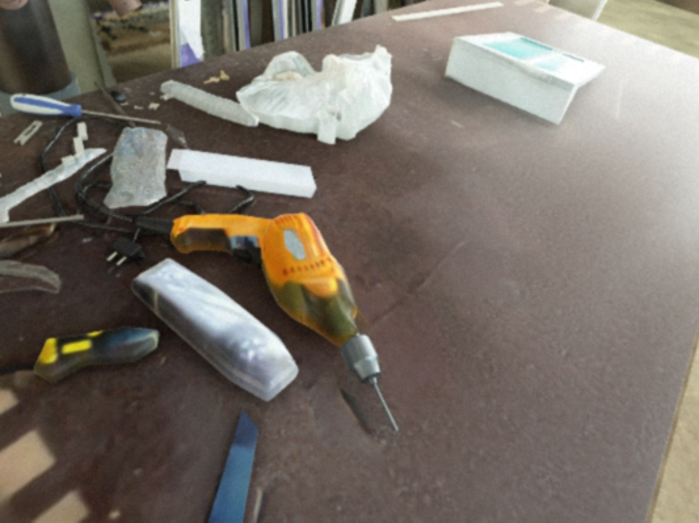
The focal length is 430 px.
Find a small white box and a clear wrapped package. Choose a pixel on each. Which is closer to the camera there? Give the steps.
Small white box: pixel (513, 59), depth: about 108.2 cm
Clear wrapped package: pixel (230, 323), depth: about 51.0 cm
Comparison: 51.0 < 108.2
Closer to the camera: clear wrapped package
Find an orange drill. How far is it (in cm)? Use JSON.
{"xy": [276, 248], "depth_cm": 57.9}
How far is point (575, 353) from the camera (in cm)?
61.0
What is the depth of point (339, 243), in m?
0.692
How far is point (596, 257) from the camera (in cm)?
76.0
